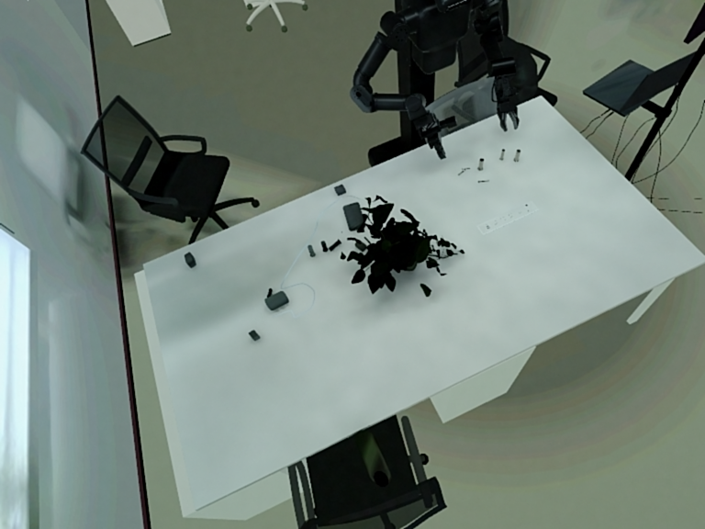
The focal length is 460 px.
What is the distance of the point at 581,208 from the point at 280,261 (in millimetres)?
1407

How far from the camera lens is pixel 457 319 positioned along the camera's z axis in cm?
190.2

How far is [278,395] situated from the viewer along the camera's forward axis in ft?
6.026

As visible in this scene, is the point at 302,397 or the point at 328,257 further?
the point at 328,257

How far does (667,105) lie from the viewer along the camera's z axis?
207.1cm

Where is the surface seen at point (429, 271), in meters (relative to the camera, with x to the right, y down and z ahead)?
(0.340, 0.031, 2.029)

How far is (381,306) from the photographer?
1974 millimetres

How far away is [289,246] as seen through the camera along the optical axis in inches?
86.16

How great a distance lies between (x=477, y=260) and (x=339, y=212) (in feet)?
2.300

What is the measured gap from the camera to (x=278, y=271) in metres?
2.127

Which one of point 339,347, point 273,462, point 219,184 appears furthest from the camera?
point 219,184

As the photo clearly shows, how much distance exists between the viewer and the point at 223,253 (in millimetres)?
2218

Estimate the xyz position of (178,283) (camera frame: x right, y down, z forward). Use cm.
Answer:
(-82.2, 8.9, 216.3)

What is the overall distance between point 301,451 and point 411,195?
126.5cm

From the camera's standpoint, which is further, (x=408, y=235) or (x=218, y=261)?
(x=218, y=261)

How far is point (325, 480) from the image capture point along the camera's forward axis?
6.424ft

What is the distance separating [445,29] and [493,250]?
3.252ft
